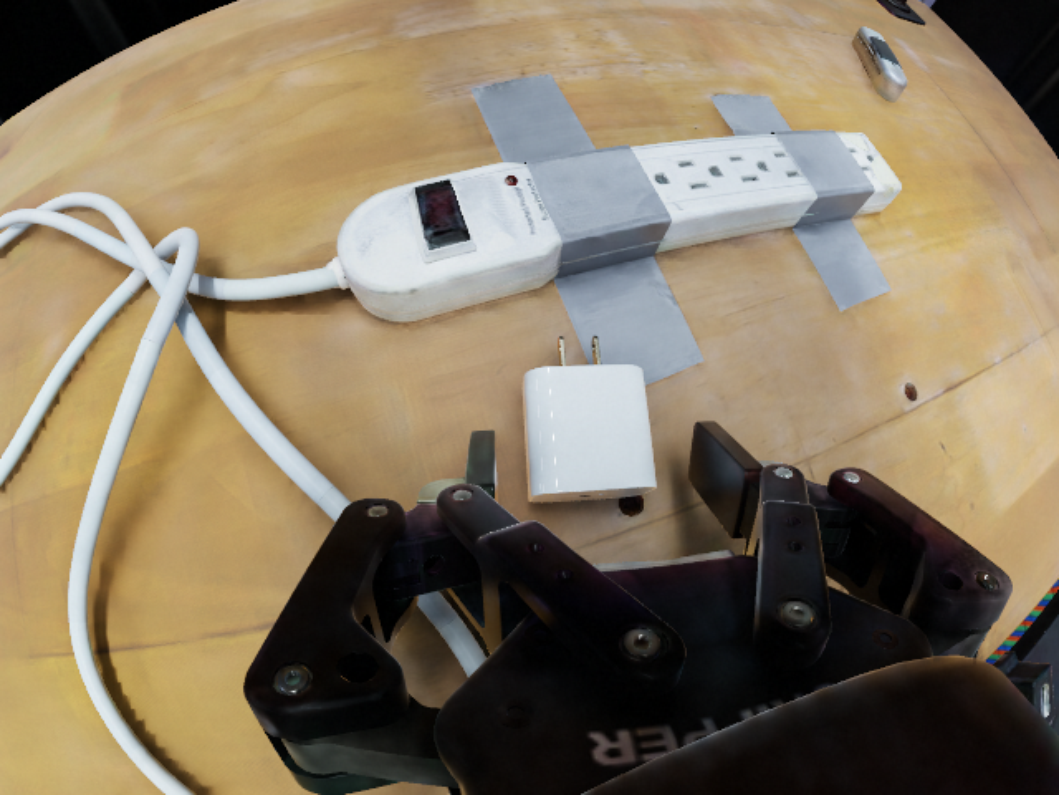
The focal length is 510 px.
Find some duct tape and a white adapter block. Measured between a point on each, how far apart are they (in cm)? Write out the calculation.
Duct tape: pixel (631, 287), depth ≈ 20.9 cm
White adapter block: pixel (568, 416), depth ≈ 16.3 cm
Difference across the image ≈ 6.1 cm
Depth difference = 20.9 - 16.3 = 4.6 cm
Total distance = √(difference across the image² + depth difference²) = √(6.1² + 4.6²) = 7.6 cm
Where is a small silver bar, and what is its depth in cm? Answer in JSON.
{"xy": [882, 70], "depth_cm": 27.2}
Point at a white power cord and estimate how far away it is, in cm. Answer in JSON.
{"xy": [182, 279], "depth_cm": 15.4}
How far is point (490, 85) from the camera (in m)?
0.25
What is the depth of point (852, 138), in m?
0.22
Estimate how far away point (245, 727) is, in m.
0.14
